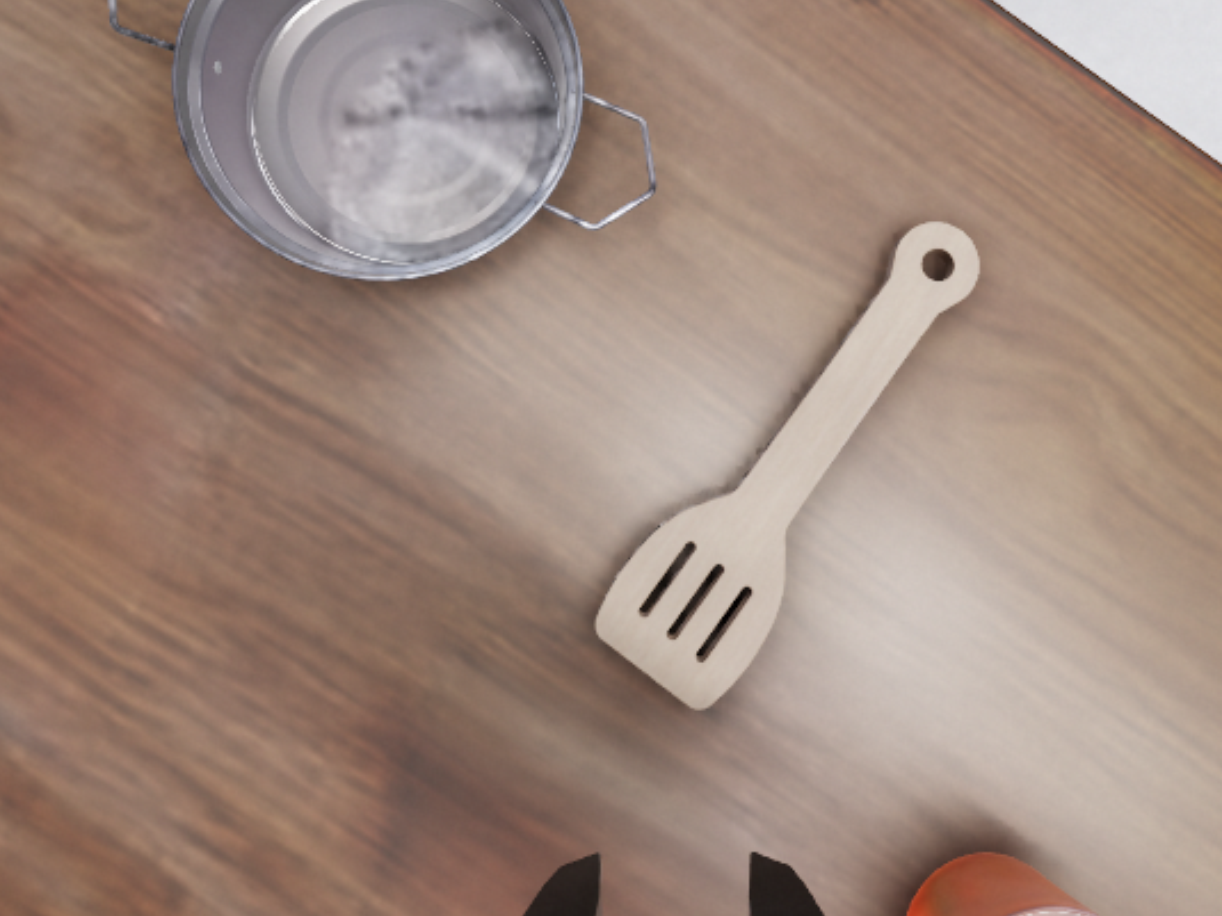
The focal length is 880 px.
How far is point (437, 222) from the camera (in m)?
0.25
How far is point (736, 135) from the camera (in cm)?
25.7
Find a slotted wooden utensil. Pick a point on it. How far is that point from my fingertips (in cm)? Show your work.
Where the fingertips would meet: at (677, 911), depth ≈ 17.4 cm
Slotted wooden utensil: at (791, 471), depth ≈ 24.5 cm
Forward = object depth - fingertip depth = 24.5 - 17.4 = 7.1 cm
Right of the fingertips ≈ 3.0 cm
Down from the fingertips ≈ -7.8 cm
Straight-line distance = √(forward² + right² + down²) = √(7.1² + 3.0² + (-7.8)²) = 11.0 cm
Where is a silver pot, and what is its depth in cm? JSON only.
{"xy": [334, 83], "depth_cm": 24.5}
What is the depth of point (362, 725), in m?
0.24
